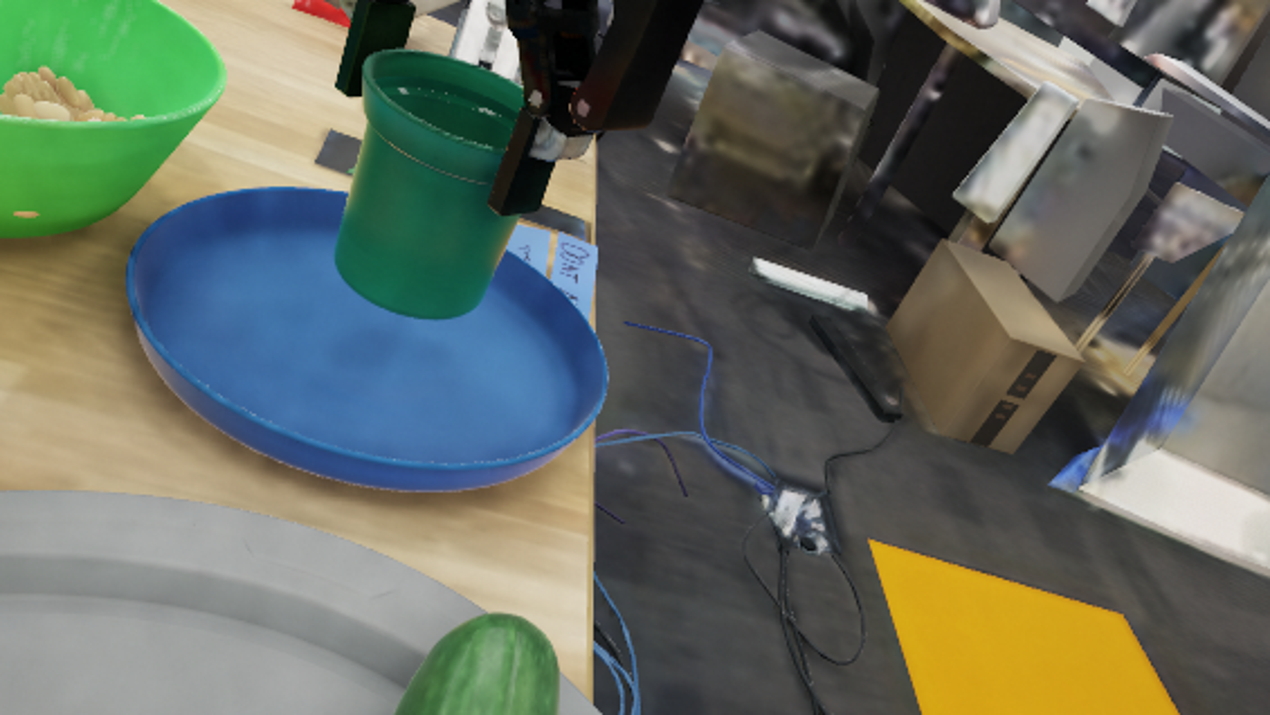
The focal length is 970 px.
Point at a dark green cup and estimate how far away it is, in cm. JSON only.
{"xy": [401, 250], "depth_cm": 34.7}
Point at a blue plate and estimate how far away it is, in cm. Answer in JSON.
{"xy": [327, 385], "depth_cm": 36.6}
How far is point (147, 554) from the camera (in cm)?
26.8
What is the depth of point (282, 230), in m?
0.431
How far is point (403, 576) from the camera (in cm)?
29.7
